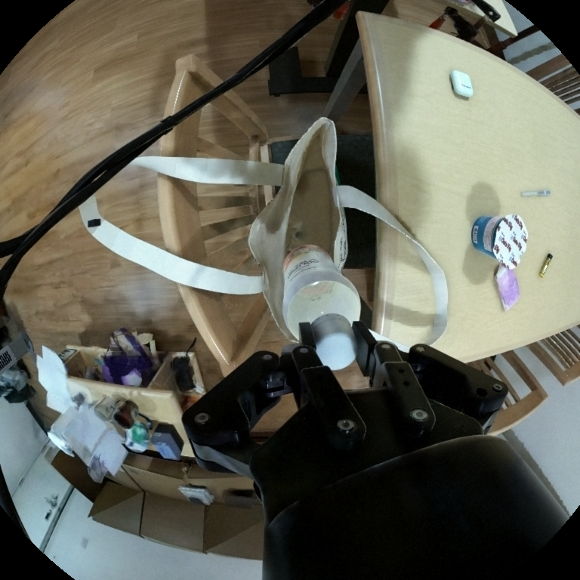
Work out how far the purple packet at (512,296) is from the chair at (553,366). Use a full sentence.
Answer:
Going straight from the purple packet at (512,296) to the chair at (553,366) covers 59.2cm.
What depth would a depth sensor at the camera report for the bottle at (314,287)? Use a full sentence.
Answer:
The bottle at (314,287) lies at roughly 18.3cm from the camera.
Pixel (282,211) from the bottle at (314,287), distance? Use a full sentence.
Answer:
distance from pixel (282,211) to the bottle at (314,287) is roughly 28.4cm
